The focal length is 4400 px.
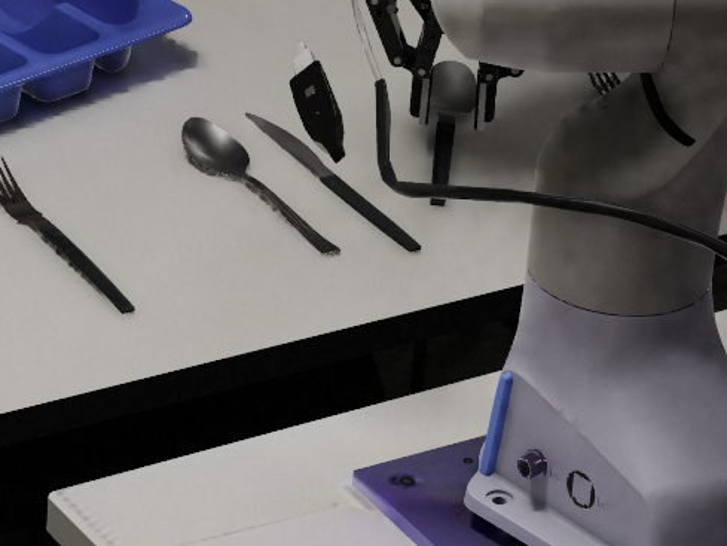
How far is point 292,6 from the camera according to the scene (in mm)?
3294

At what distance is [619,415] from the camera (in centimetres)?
255.7

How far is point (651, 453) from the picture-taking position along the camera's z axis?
254.8cm

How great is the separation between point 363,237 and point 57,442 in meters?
0.416

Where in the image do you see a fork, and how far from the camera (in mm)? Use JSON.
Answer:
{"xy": [121, 302], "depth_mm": 2883}

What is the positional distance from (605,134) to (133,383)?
1.388 ft

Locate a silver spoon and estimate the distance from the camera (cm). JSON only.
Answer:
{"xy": [202, 134], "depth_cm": 308.6}

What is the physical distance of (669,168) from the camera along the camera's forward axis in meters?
2.512

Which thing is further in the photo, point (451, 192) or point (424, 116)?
point (424, 116)

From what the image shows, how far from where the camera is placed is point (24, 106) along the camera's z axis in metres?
3.121

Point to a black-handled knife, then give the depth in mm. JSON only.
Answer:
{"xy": [324, 174], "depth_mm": 3062}

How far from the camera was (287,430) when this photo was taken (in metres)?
2.731

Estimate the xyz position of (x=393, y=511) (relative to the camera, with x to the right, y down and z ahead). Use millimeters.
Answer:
(18, 143, 2645)

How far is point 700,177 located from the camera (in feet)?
8.272

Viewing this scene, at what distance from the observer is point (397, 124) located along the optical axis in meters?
3.144

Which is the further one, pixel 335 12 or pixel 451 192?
pixel 335 12

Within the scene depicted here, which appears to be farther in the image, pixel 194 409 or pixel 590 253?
pixel 194 409

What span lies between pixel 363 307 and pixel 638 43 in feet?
1.622

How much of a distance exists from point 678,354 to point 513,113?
625 millimetres

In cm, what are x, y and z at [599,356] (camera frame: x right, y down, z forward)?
(13.8, 4.9, 256.3)
